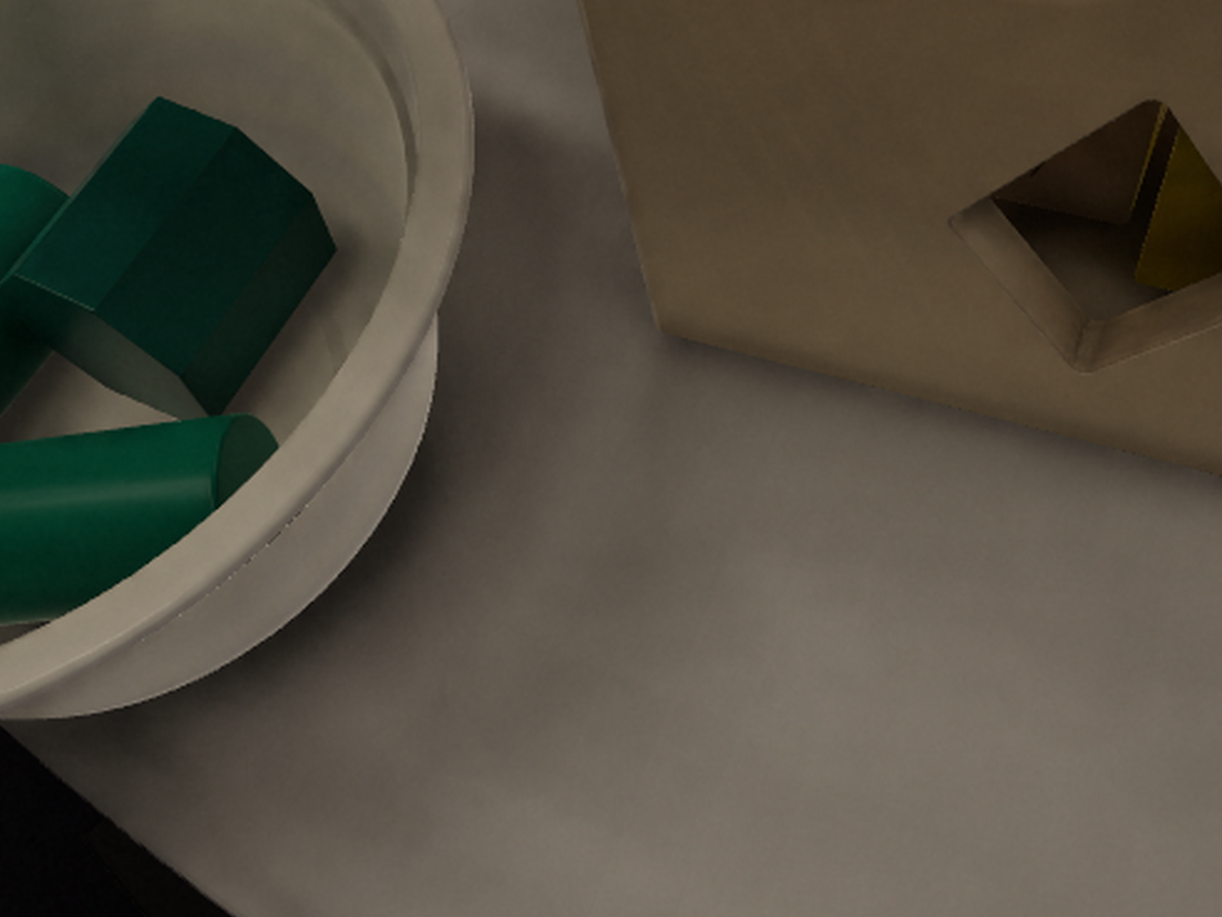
From the image, the width of the green block at x=165, y=306 is estimated at 40 millimetres.
In this image, the depth of the green block at x=165, y=306 is roughly 202 millimetres.
